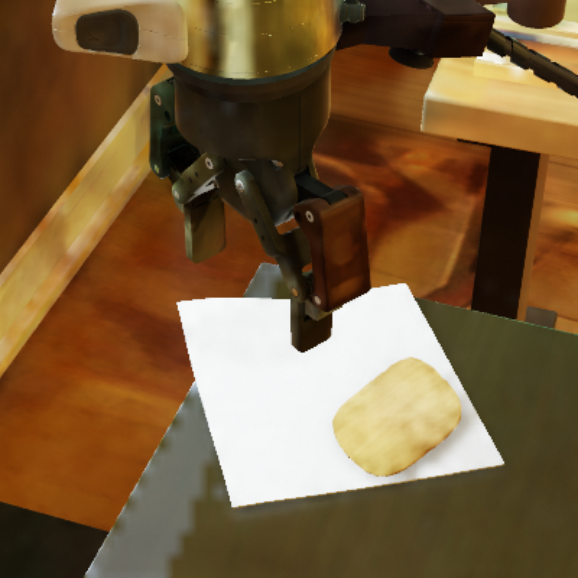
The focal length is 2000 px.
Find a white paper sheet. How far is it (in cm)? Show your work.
Pixel: (266, 451)
Opposite edges: (203, 406), (451, 367)
Span in the image = √((451 − 203)² + (406 − 367)²) = 251 px
Actual span ≈ 16.4 cm
Depth = focal length × actual span / span in the image = 2000 × 16.4 / 251 = 130.7 cm
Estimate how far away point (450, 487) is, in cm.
119.2
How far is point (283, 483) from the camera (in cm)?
119.3
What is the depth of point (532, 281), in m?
2.55
